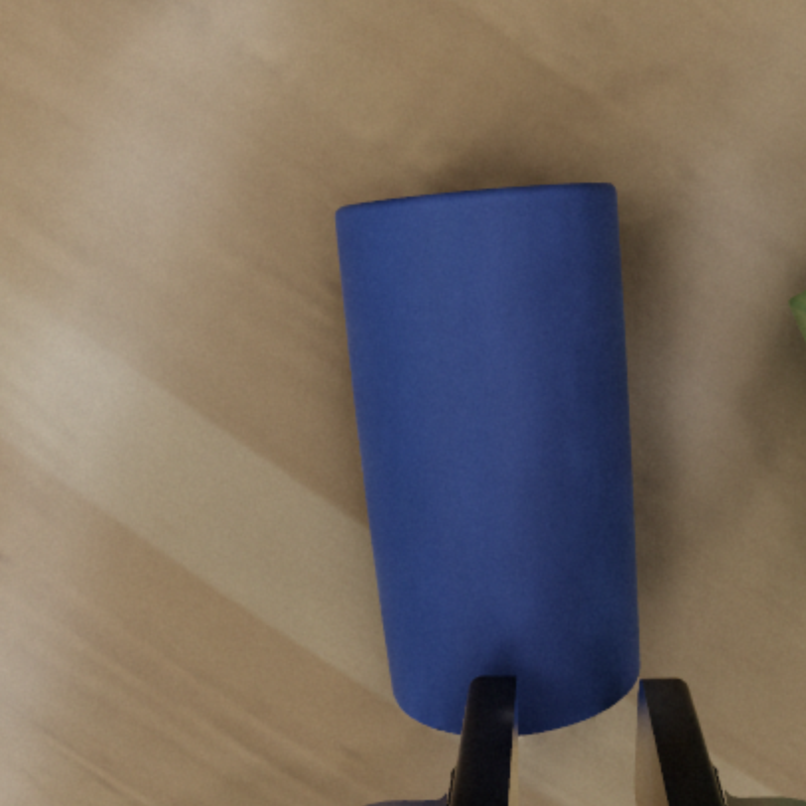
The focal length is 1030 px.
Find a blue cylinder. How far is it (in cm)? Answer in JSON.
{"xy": [481, 366], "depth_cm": 12.5}
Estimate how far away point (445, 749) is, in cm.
18.8
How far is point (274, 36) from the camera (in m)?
0.148
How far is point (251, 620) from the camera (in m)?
0.180
